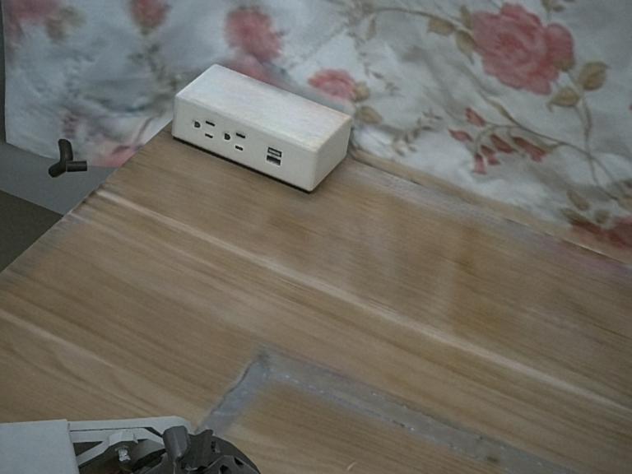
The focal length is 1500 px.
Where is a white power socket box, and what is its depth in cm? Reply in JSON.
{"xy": [230, 105], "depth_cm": 129.7}
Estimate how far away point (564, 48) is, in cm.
113.6
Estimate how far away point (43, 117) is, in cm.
135.9
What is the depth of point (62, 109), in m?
1.35
